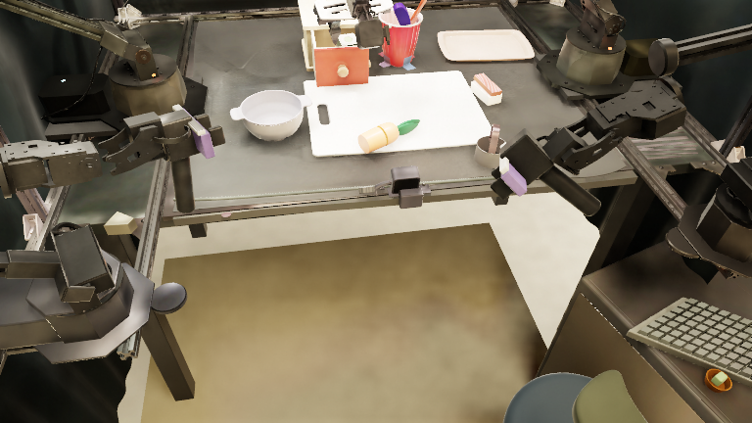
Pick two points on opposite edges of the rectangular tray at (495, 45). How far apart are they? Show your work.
True size ~ 22.4 cm
Opposite edges: (439, 45), (530, 45)
Apparent size = 530 - 439 = 91 px
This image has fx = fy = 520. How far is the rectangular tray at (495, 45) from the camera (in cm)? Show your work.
Depth = focal length * true size / apparent size = 520 * 22.4 / 91 = 128.0 cm
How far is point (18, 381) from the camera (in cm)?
75.8
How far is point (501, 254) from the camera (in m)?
1.822
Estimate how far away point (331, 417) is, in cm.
139.2
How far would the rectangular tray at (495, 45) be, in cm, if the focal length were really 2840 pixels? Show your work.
Depth = focal length * true size / apparent size = 2840 * 22.4 / 91 = 699.1 cm
